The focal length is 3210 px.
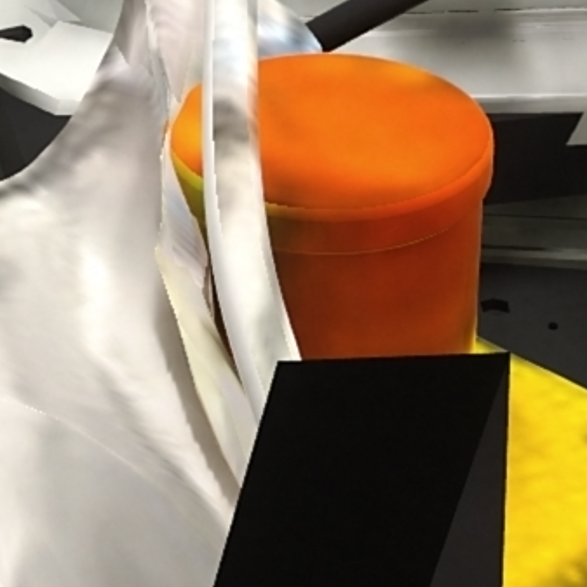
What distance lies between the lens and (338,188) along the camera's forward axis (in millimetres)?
378

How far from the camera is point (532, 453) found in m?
0.401

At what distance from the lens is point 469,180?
1.258ft

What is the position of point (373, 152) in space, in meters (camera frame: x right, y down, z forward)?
(0.010, -0.017, 0.386)

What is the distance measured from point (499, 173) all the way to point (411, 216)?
162 millimetres

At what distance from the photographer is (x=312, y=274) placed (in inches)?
14.99

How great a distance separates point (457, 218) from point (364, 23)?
0.069m

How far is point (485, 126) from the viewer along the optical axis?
0.392 metres

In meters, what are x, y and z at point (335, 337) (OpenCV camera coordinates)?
(0.005, 0.005, 0.385)

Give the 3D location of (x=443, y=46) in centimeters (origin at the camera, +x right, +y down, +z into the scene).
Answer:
(2.5, -4.2, 54.9)

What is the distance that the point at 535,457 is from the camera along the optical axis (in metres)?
0.400

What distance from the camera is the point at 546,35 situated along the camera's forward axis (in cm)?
55.2

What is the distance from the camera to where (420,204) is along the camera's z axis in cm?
37.8

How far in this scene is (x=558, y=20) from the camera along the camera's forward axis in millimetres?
553
